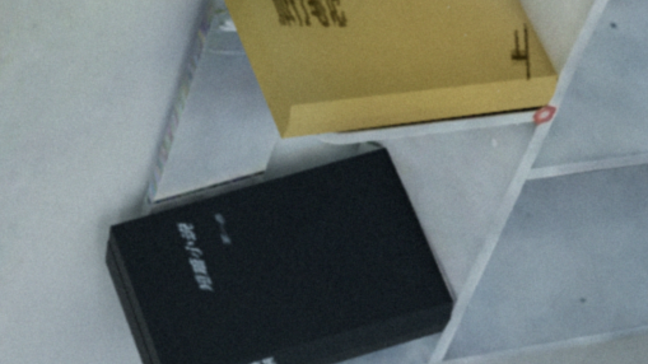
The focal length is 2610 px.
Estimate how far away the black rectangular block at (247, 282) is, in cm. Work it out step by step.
Real size ≈ 23.1 cm
Edge pixels: (135, 315), (423, 231)
Size in the image = √((423 − 135)² + (315 − 231)²) = 300 px
Depth = focal length × real size / size in the image = 2610 × 23.1 / 300 = 201.0 cm
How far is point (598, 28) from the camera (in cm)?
199.0
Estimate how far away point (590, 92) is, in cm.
193.3
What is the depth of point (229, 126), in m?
1.93
